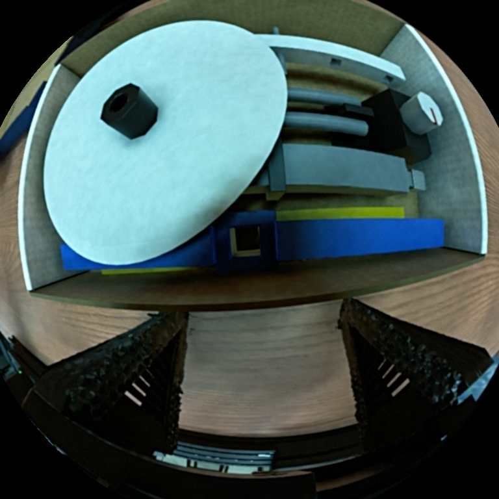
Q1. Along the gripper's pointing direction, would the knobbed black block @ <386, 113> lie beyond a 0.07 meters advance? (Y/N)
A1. N

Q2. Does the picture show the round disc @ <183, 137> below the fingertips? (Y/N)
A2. N.

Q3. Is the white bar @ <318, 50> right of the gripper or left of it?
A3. Going by the photo, right.

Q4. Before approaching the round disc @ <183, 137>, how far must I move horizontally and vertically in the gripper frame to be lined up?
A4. Go 3.6 centimeters left and 8.2 centimeters up.

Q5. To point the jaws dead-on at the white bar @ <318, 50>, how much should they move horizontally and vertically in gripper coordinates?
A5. Shift 2.9 centimeters right and 14.5 centimeters up.

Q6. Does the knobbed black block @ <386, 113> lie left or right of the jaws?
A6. The answer is right.

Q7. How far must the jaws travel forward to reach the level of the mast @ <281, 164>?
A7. Looks like 1.4 centimeters.

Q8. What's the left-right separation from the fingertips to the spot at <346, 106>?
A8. Looks like 4.3 centimeters right.

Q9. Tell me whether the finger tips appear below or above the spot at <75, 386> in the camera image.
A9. In the camera image, the finger tips are above the spot at <75, 386>.

